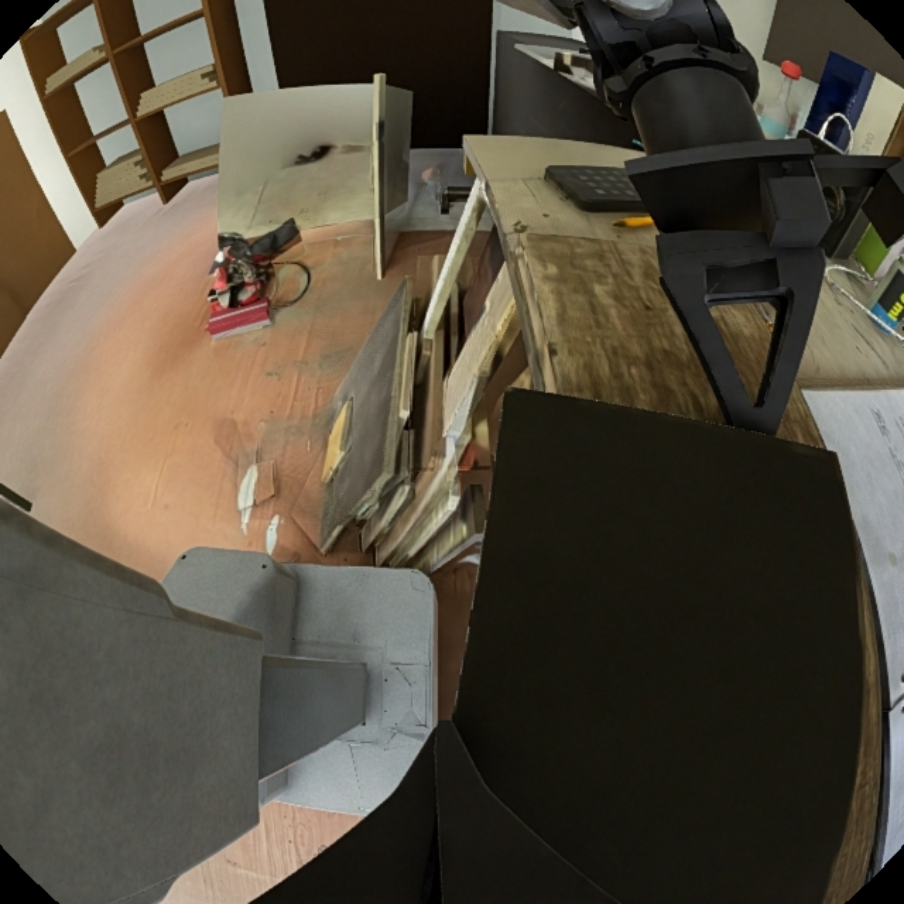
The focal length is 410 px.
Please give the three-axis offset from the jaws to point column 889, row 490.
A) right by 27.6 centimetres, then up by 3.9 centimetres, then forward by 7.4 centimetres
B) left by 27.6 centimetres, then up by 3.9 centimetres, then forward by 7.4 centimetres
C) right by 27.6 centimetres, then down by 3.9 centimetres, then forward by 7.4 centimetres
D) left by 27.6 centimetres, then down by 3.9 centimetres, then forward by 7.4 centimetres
A) right by 27.6 centimetres, then up by 3.9 centimetres, then forward by 7.4 centimetres
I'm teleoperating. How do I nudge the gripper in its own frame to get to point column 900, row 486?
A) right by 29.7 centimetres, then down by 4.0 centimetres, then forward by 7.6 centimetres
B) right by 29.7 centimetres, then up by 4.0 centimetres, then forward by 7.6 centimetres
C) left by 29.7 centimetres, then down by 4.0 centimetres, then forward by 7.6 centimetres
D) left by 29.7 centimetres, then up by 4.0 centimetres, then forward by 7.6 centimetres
B) right by 29.7 centimetres, then up by 4.0 centimetres, then forward by 7.6 centimetres
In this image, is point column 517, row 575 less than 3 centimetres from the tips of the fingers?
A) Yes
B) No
B) No
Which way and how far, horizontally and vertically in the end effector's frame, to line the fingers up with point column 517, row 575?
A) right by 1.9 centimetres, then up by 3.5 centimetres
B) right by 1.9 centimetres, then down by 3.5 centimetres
A) right by 1.9 centimetres, then up by 3.5 centimetres
